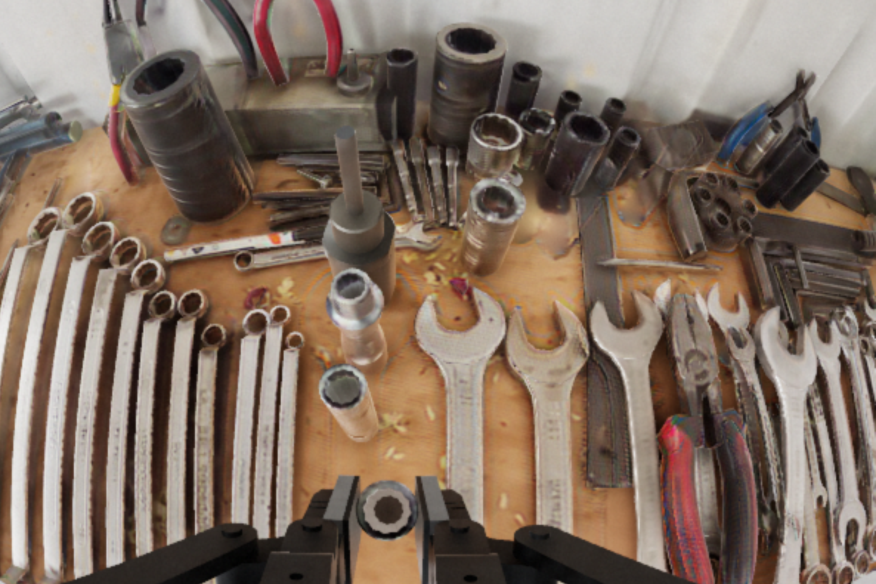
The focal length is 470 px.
> Compared with the jaws, is the pliers at (x=742, y=534) on the left or the right?
Right, judging by the image.
> Straight-line distance, gripper fingertips to the silver open end wrench at (x=649, y=327)?
It measures 21.0 cm.
> Give the along-axis distance from the fingertip plane to the large dark cylinder at (x=451, y=111).
About 15.6 cm along the axis.
